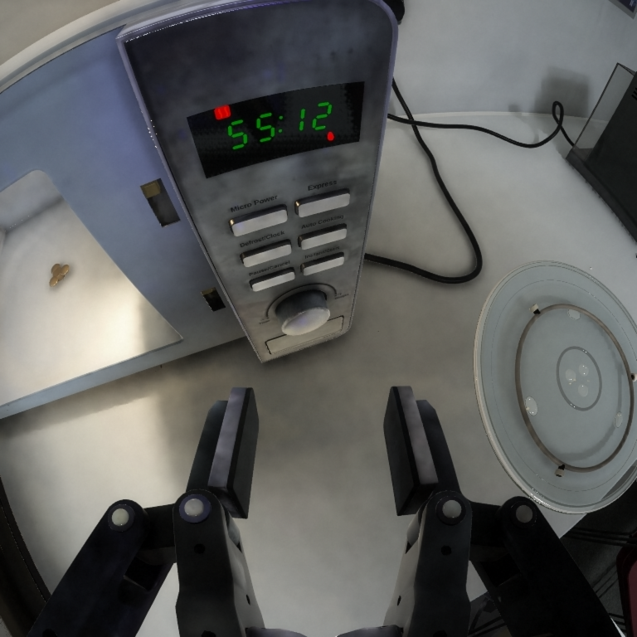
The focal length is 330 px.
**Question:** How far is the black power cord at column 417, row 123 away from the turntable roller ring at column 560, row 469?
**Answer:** 44.5 centimetres

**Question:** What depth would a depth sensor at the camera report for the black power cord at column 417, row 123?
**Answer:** 38.4 centimetres

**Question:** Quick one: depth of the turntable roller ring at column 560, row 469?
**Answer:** 20.7 centimetres

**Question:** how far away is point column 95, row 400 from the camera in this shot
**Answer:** 25.7 centimetres

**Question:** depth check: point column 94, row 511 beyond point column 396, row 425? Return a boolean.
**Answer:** True

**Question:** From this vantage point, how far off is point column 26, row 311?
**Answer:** 25.8 centimetres

